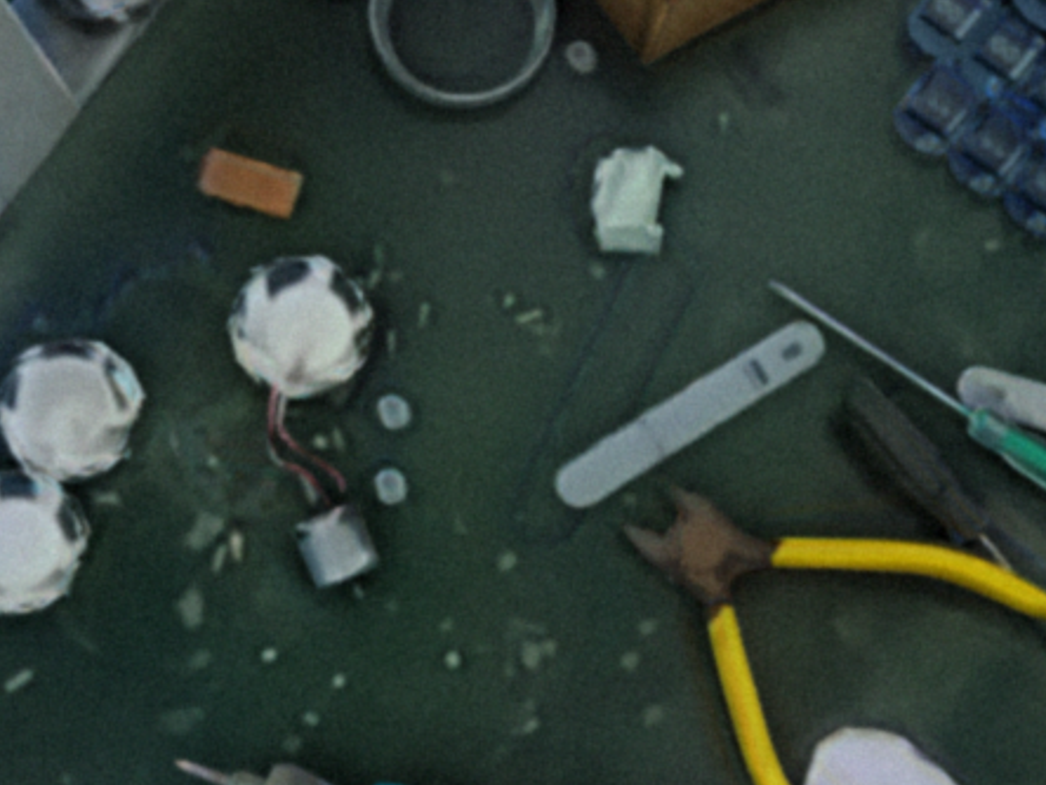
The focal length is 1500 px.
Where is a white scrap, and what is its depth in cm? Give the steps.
Pixel: (861, 783)
Edges: (808, 774), (947, 774)
Apparent span = 947 − 808 = 139 px
True span ≈ 4.2 cm
Depth = focal length × true span / apparent span = 1500 × 4.2 / 139 = 45.3 cm
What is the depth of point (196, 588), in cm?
45.8
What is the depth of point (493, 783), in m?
0.45
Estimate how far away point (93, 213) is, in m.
0.47
